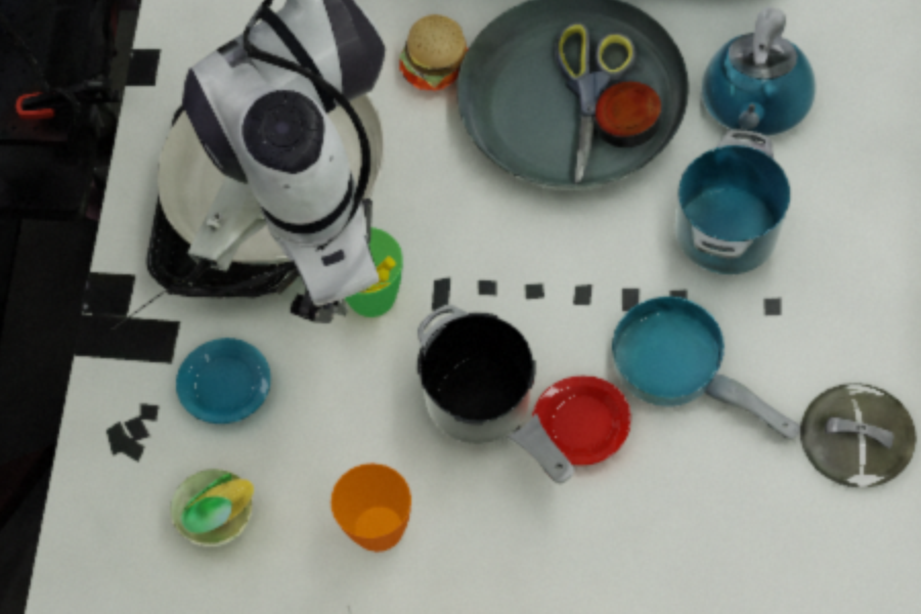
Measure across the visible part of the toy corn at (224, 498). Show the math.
Physical size ≈ 7.8 cm
Edge pixels: (186, 527), (248, 480)
Apparent size = √((248 − 186)² + (527 − 480)²) = 78 px
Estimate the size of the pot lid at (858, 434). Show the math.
Physical size ≈ 11.4 cm
Edge pixels: (800, 434), (916, 434)
Apparent size = 916 − 800 = 116 px
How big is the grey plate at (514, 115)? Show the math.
Physical size ≈ 24.1 cm
Edge pixels: (497, 165), (648, 14)
Apparent size = √((648 − 497)² + (165 − 14)²) = 214 px
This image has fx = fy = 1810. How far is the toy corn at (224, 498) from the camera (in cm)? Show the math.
Depth = focal length × physical size / apparent size = 1810 × 7.8 / 78 = 181.0 cm
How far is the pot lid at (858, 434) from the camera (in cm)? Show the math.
Depth = focal length × physical size / apparent size = 1810 × 11.4 / 116 = 177.9 cm
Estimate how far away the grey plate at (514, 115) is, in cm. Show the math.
Depth = focal length × physical size / apparent size = 1810 × 24.1 / 214 = 203.8 cm
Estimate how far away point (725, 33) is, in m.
2.01
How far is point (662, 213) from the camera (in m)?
1.93
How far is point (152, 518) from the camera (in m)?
1.83
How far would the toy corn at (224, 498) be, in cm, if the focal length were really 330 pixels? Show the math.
Depth = focal length × physical size / apparent size = 330 × 7.8 / 78 = 33.0 cm
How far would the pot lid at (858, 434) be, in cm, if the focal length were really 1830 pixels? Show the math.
Depth = focal length × physical size / apparent size = 1830 × 11.4 / 116 = 179.8 cm
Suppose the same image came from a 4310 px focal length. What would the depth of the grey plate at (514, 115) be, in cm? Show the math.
Depth = focal length × physical size / apparent size = 4310 × 24.1 / 214 = 485.4 cm
